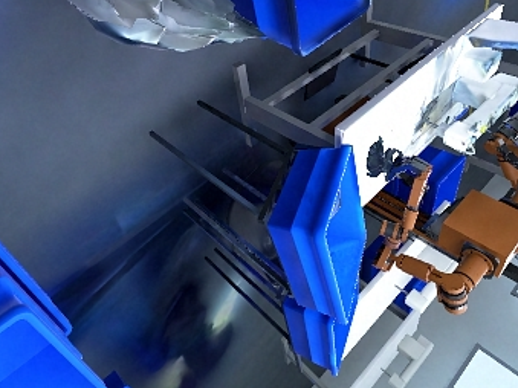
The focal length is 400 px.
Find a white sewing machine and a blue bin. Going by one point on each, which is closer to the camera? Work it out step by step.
White sewing machine: at (489, 107), depth ≈ 179.2 cm
Blue bin: at (307, 202), depth ≈ 126.4 cm
Compare the depths: 126.4 < 179.2
Closer: blue bin
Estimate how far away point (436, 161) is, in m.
3.08
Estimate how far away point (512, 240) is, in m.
1.82
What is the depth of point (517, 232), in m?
1.85
